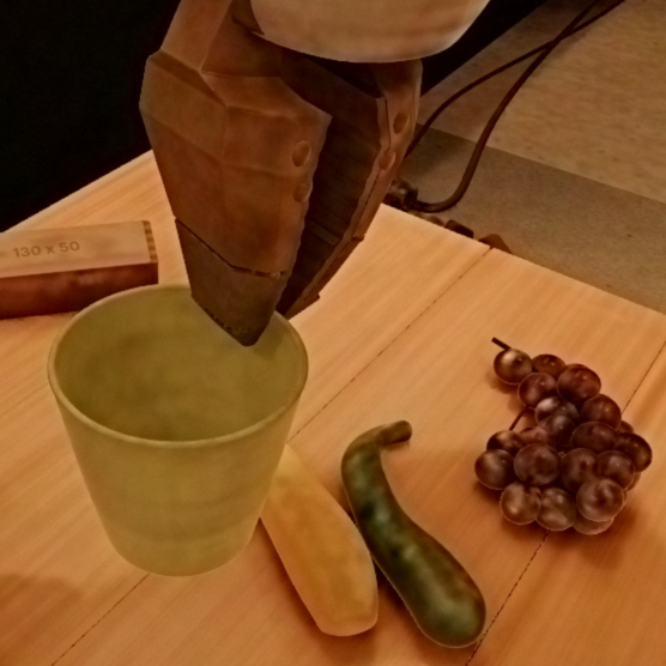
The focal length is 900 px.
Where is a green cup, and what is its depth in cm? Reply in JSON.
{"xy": [163, 427], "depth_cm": 34.1}
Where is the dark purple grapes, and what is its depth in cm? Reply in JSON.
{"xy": [598, 454], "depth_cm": 49.3}
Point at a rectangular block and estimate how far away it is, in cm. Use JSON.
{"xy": [49, 259], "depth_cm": 59.6}
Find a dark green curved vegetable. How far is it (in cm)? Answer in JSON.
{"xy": [419, 557], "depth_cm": 43.5}
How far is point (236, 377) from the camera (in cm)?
32.4
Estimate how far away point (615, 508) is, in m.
0.460
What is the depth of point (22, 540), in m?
0.471
